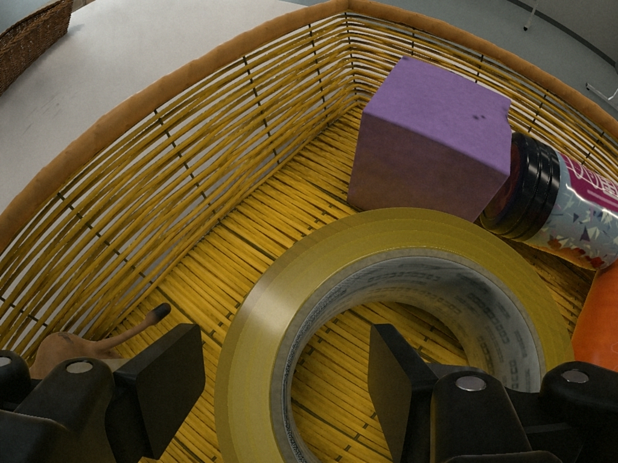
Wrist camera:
[INFO] farther object (the yellow tape seen at (451, 274) | the yellow basket seen at (265, 221)): yellow basket
[INFO] measured distance the point at (314, 166) to the purple block seen at (413, 135) (inches): 2.9
[INFO] 3D dist the brown wicker basket seen at (43, 29) to the point at (382, 86) (inches): 22.8
[INFO] the yellow basket seen at (265, 221) to the yellow tape seen at (451, 274) straight line (inches): 3.6
[INFO] depth to the brown wicker basket seen at (43, 29) (inches): 11.4
